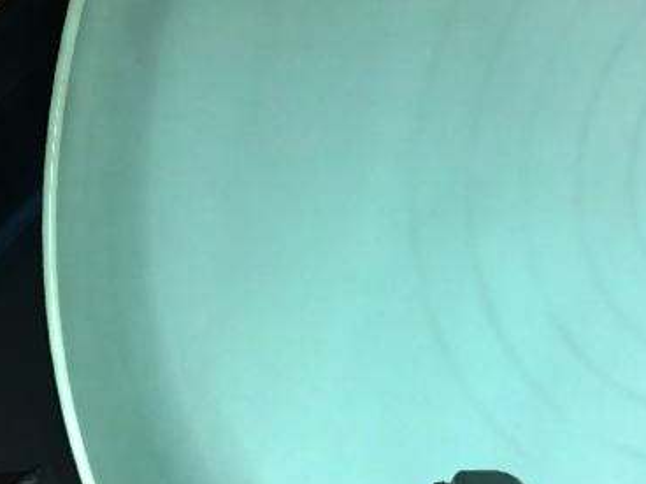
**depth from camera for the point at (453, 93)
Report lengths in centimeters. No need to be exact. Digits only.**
16

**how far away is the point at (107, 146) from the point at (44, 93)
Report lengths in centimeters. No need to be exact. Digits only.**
1

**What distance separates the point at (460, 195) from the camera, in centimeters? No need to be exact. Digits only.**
16

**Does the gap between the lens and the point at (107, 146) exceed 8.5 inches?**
Nope.

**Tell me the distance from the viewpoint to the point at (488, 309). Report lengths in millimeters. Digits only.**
170

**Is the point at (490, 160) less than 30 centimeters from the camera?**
Yep.

